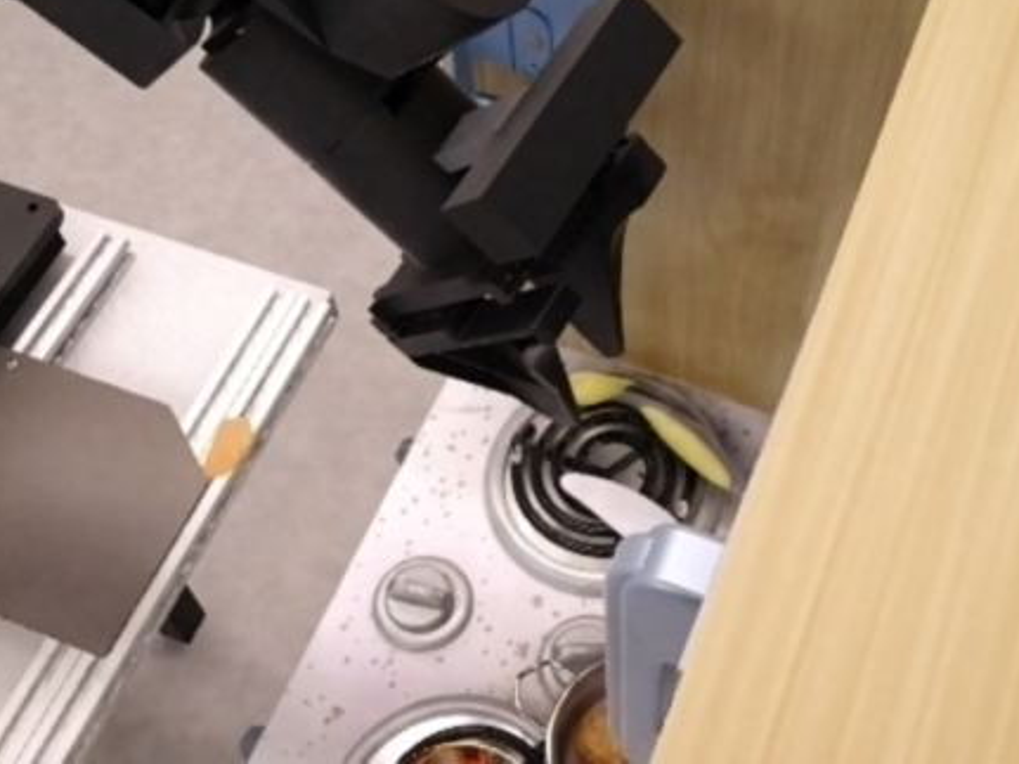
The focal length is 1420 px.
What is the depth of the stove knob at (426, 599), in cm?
77.1
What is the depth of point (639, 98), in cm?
43.9
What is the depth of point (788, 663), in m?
0.28
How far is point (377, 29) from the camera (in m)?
0.42
